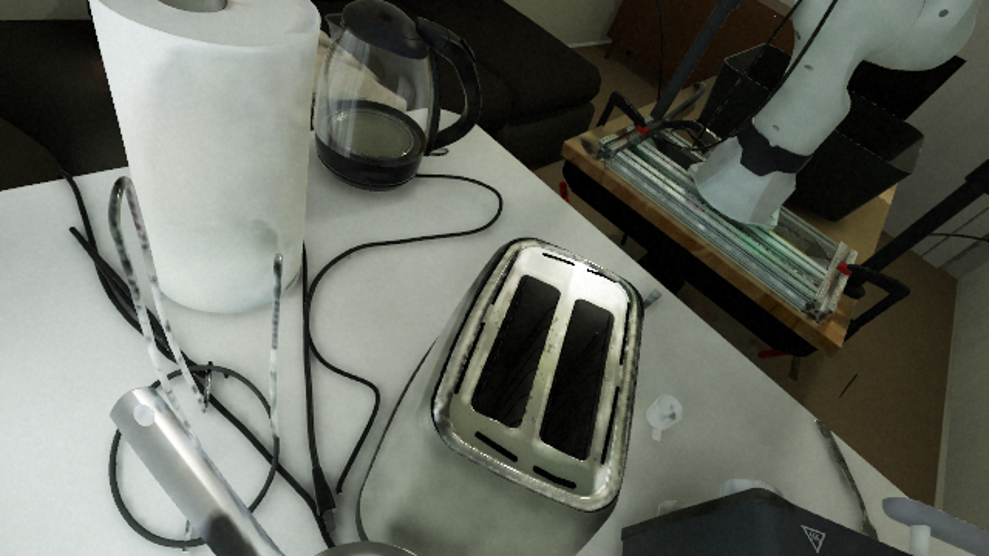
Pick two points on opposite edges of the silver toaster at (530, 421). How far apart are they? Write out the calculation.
Physical size ≈ 17.5 cm
Opposite edges: (412, 374), (626, 460)
Size in pixels = √((626 - 412)² + (460 - 374)²) = 231 px
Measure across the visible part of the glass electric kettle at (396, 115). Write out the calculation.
Physical size ≈ 20.7 cm
Opposite edges: (388, 185), (408, 17)
Size in pixels = √((408 - 388)² + (185 - 17)²) = 169 px
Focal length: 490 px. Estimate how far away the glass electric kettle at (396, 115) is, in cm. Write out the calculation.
Depth = focal length · physical size / size in pixels = 490 · 20.7 / 169 = 60.0 cm
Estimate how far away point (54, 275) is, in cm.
46.5
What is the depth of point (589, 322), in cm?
42.3
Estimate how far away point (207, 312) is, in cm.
49.1
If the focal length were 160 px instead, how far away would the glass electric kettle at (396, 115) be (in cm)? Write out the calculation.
Depth = focal length · physical size / size in pixels = 160 · 20.7 / 169 = 19.6 cm
